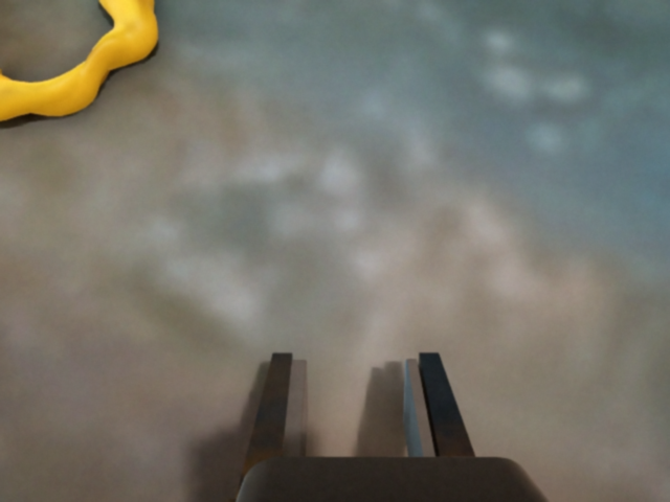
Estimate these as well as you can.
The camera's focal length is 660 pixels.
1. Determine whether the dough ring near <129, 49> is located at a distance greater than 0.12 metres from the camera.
yes
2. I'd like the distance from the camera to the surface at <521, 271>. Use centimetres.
Roughly 16.7 centimetres from the viewpoint.
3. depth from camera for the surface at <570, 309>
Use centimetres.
16.6 centimetres from the camera.
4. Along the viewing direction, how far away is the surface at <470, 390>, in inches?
Maybe 6.4 inches.
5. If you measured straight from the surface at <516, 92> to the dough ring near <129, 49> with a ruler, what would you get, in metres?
0.103 metres or so.
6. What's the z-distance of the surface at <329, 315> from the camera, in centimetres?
Depth: 16.5 centimetres.
